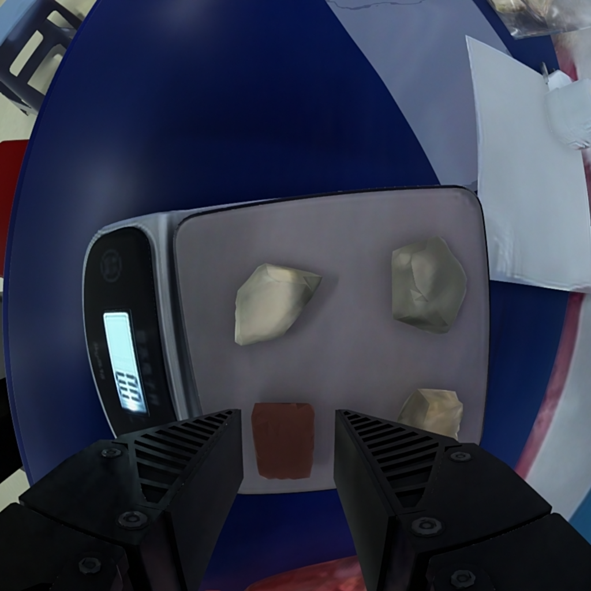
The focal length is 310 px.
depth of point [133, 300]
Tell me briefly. It's roughly 12.1 cm from the lens.
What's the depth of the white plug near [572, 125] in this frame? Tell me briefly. Looks like 11.8 cm.
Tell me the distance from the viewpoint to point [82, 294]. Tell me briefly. I'd estimate 13.3 cm.
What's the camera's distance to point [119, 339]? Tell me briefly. About 12.6 cm from the camera.
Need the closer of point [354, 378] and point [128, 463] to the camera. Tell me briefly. That would be point [128, 463].
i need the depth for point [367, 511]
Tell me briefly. Around 4.8 cm.
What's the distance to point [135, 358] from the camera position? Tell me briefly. 12.4 cm or so.
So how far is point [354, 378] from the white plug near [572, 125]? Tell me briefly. Roughly 21.5 cm.
